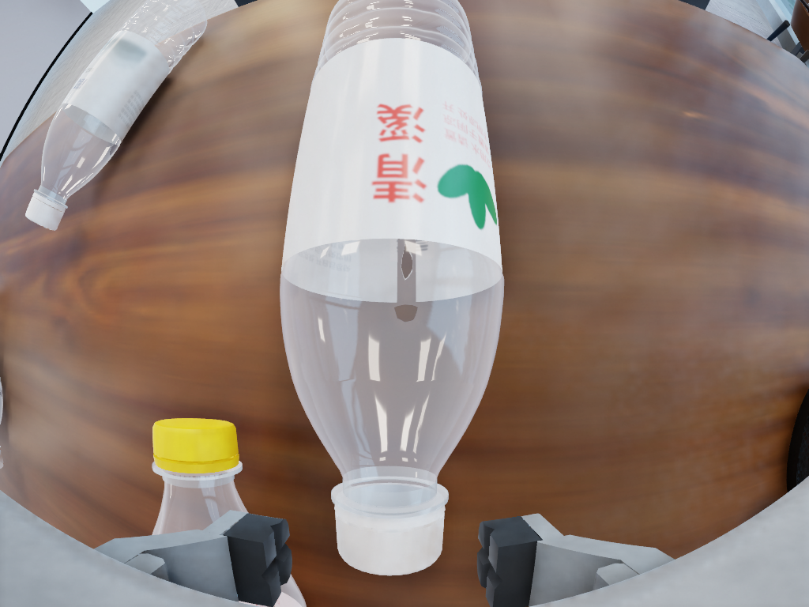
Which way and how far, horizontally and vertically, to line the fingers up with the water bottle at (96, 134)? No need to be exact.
left: 8 inches, up: 7 inches
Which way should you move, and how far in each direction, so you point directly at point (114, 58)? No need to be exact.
left: 8 inches, up: 9 inches
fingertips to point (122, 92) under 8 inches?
no
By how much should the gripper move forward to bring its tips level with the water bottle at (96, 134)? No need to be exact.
2 inches
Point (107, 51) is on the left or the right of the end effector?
left
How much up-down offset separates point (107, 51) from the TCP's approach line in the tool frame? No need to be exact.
up: 10 inches
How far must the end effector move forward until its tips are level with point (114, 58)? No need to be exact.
1 inch
